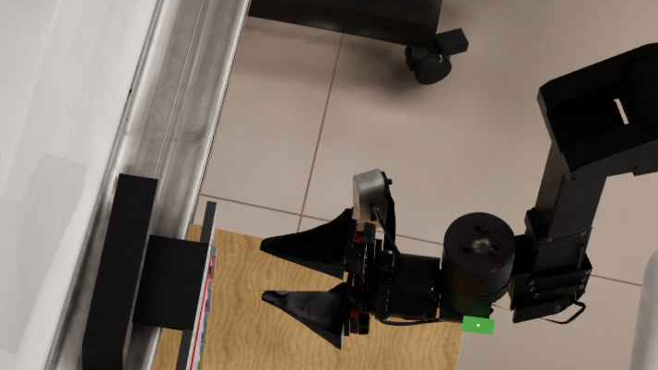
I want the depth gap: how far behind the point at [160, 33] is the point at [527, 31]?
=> 1.3 m.
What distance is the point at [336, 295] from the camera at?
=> 1.9 m.
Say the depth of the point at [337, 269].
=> 1.8 m.
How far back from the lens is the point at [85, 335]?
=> 1.6 m.
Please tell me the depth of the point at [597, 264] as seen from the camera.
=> 2.8 m.
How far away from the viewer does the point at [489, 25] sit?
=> 3.1 m.
